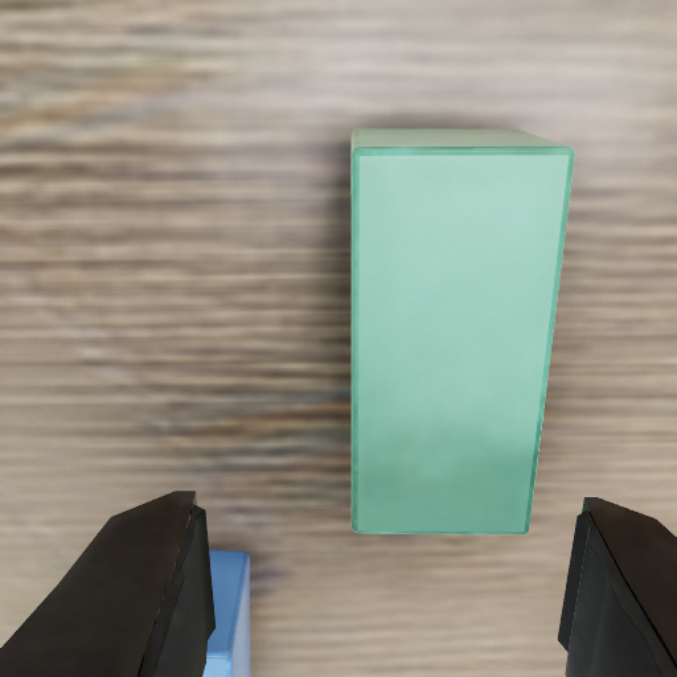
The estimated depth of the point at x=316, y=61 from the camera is 4 inches.
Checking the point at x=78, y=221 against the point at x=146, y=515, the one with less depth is the point at x=146, y=515.
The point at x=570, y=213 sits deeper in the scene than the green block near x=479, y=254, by 1 inch.
